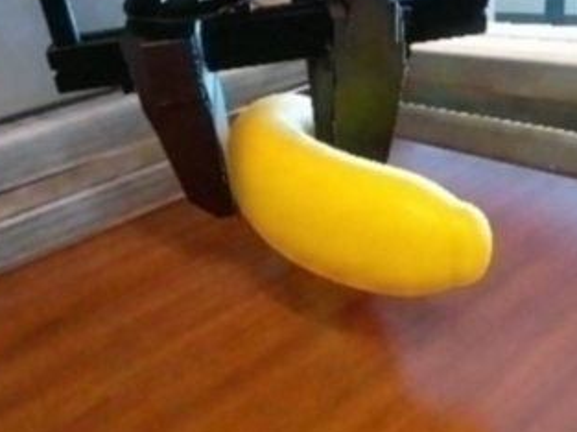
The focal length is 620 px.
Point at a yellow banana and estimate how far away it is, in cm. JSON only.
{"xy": [364, 209], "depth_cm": 11.1}
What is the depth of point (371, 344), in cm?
13.0
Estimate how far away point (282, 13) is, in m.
0.138
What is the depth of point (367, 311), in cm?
14.1
